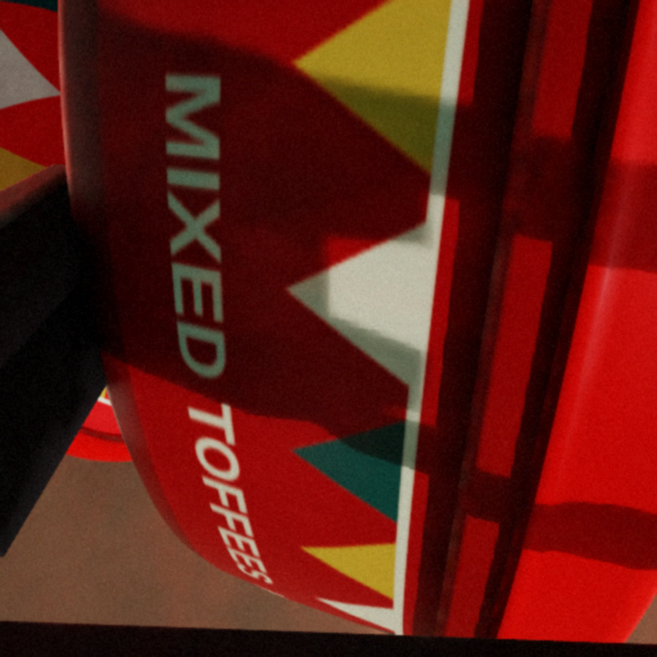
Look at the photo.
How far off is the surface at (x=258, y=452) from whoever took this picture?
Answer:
7 centimetres
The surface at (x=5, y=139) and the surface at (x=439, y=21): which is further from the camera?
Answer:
the surface at (x=5, y=139)
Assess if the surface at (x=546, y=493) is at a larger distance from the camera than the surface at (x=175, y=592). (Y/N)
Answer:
N
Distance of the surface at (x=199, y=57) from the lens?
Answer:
6 centimetres
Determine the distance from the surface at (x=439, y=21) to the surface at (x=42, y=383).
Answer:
5 centimetres
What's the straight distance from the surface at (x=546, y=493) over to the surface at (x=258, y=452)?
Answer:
3 centimetres
